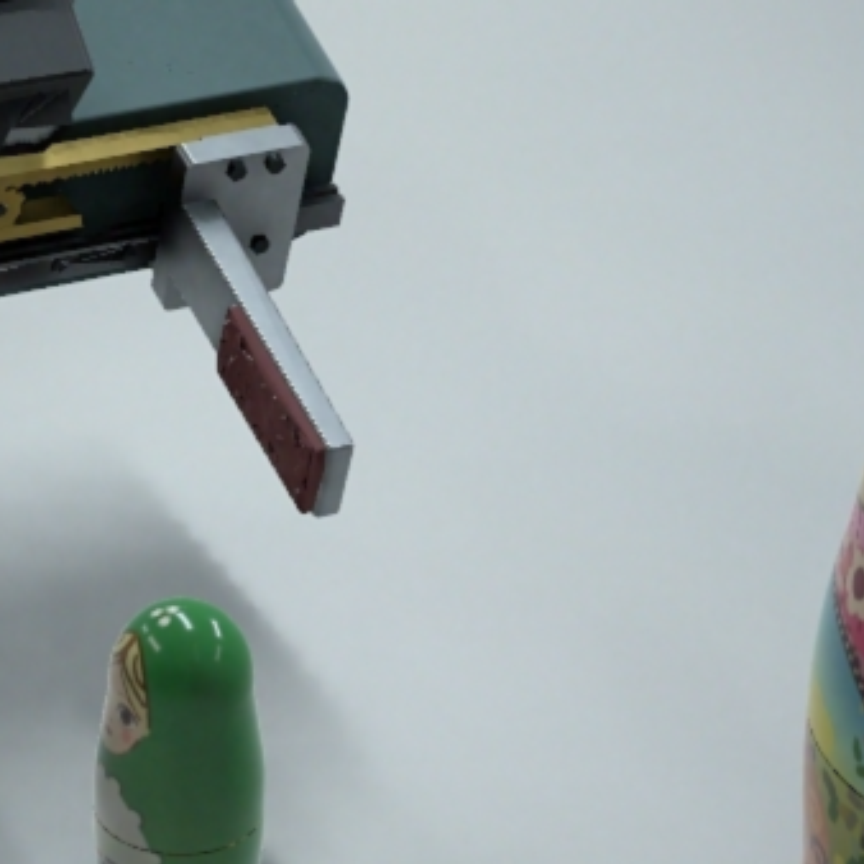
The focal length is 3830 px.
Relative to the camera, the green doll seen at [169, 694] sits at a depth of 26.4 in.
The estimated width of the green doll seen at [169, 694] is 1.1 in.
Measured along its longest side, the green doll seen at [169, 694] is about 1.8 in.
